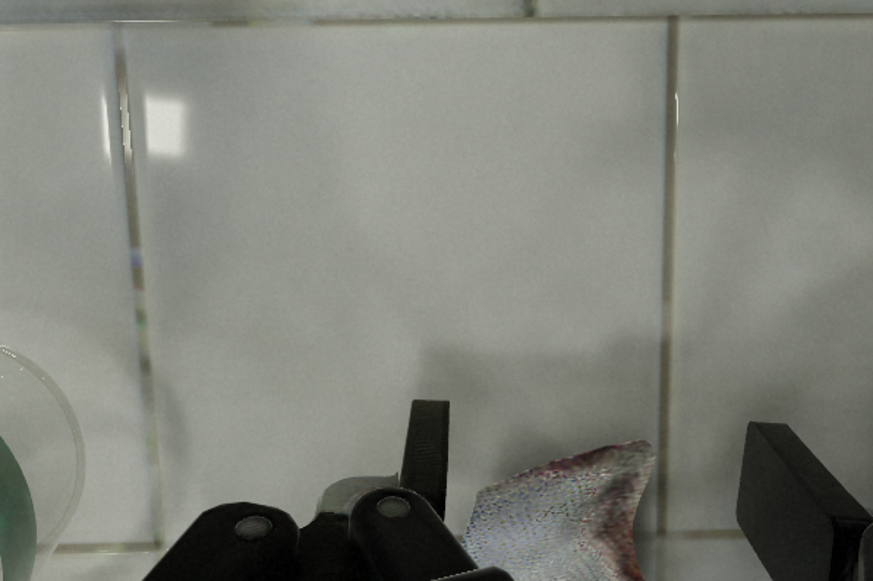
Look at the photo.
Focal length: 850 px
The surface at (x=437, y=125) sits three inches from the gripper's fingertips.
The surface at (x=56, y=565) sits five inches from the gripper's fingertips.
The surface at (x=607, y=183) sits two inches from the gripper's fingertips.
